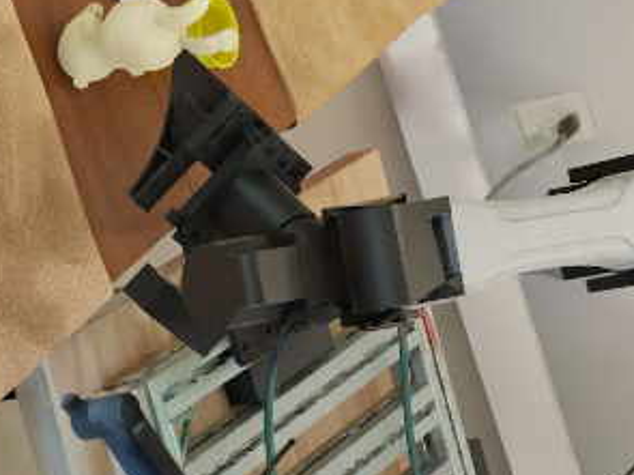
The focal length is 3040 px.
1. In this picture, how far from the camera is point (x=35, y=338)? Reply in plain English.
2.12 m.
2. Distance from camera: which is greater, point (x=372, y=13) or point (x=110, y=467)? Reply in plain English.
Looks like point (x=372, y=13).
3. How far into the scene is the cream bunny figurine located at (x=140, y=33), counting from the camera? Reply in plain English.
Estimated at 2.16 m.
4. i need the depth for point (x=153, y=164)
Reply in plain English.
About 2.06 m from the camera.
